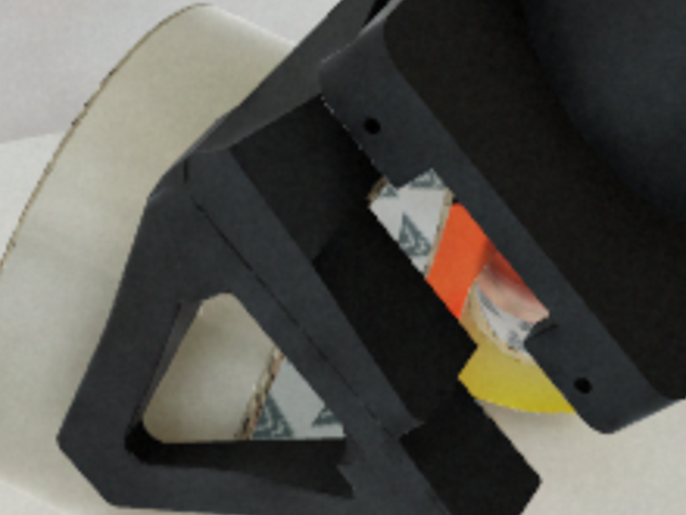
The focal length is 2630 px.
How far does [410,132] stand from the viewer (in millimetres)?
340

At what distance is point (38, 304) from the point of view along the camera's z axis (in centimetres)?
40.4

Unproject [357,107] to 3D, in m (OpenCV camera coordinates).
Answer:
(0.002, -0.019, 0.342)

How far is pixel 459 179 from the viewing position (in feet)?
1.12

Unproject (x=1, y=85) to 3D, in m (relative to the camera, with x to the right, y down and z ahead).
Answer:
(-0.092, -0.046, 0.724)

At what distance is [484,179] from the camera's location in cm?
33.9

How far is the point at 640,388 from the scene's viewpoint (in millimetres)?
346

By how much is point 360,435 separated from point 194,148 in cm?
4.4

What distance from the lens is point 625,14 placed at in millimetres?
346

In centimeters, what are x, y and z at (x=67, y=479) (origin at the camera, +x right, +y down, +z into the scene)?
(-4.3, 3.5, 41.7)

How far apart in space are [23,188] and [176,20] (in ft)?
0.90

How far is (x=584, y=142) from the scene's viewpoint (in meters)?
0.36

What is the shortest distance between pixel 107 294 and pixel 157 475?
0.093 feet

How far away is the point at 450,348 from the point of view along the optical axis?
1.166 feet

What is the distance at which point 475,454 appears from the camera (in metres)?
0.36
